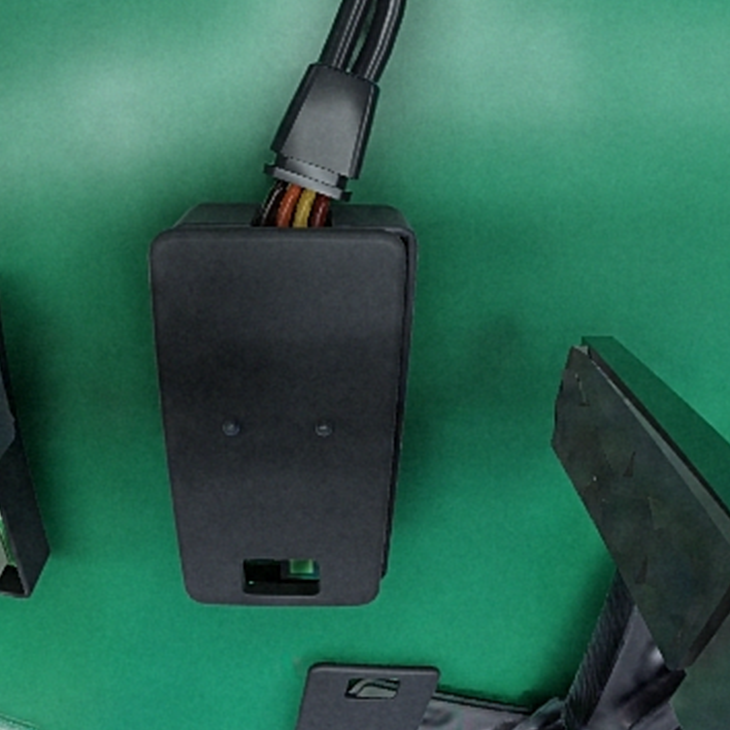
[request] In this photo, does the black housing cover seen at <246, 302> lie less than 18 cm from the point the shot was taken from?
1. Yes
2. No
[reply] 1
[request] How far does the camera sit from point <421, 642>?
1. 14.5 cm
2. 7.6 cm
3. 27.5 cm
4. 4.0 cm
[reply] 1
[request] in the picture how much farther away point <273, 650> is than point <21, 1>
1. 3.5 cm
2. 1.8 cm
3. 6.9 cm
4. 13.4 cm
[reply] 3
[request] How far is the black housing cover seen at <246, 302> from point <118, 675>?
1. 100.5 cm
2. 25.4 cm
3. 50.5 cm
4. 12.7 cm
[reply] 4
